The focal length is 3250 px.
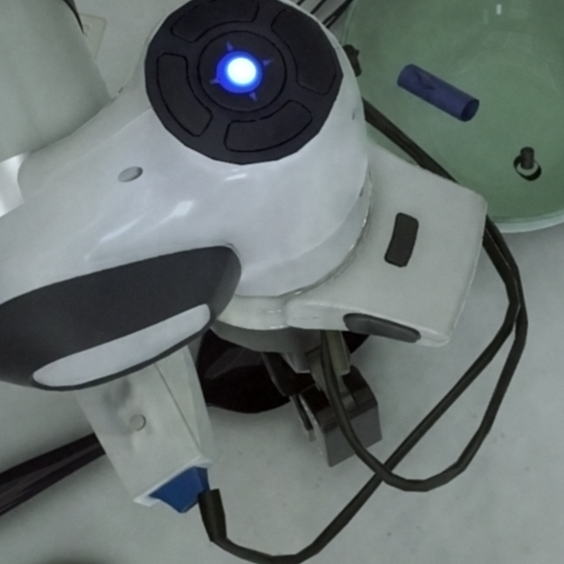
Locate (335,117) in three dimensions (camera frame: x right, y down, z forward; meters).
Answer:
(0.019, -0.059, 1.156)

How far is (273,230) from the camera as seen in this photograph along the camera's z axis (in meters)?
1.188

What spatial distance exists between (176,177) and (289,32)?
6.7cm

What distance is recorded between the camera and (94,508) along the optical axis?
146.4 centimetres

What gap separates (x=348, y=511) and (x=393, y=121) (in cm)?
24.1

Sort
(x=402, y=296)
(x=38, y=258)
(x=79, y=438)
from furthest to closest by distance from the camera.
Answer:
(x=79, y=438) > (x=402, y=296) > (x=38, y=258)

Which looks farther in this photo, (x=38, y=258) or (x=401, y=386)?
(x=401, y=386)

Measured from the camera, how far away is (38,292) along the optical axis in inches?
45.88

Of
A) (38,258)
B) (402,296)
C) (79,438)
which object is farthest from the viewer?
(79,438)

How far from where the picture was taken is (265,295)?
1262mm

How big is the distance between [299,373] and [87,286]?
0.830 feet

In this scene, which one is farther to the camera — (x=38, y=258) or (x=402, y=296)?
(x=402, y=296)

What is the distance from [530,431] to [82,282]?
35.8cm

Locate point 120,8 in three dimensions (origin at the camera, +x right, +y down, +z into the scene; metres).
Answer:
(-0.077, -0.130, 1.535)

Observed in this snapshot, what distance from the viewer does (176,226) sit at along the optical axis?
3.823 ft

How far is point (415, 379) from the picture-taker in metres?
1.476

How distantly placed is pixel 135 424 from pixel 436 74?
0.298 m

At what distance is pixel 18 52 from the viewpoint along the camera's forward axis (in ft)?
3.915

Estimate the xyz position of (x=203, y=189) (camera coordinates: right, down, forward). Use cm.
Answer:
(-2.8, -3.3, 115.0)

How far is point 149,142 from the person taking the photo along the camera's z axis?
114.8cm

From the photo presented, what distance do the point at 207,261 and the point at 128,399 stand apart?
0.132m

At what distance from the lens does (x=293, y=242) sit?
1.206 m
